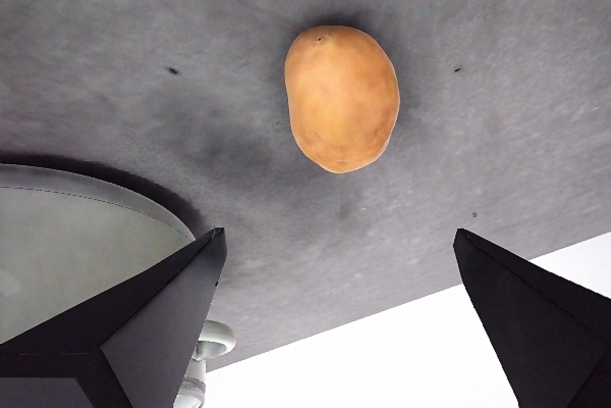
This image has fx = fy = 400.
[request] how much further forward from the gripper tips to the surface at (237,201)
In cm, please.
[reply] about 15.4 cm
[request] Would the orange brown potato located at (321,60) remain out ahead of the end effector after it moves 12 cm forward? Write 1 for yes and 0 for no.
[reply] 0
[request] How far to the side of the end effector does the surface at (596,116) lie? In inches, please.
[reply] right 9.2 in
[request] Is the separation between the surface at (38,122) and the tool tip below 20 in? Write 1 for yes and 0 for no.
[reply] 1
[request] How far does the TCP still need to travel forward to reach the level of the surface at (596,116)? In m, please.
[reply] about 0.214 m
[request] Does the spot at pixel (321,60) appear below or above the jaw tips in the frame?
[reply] above
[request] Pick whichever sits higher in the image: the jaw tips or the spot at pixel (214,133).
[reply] the spot at pixel (214,133)
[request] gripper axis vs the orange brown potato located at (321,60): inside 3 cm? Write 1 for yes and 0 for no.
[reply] 0
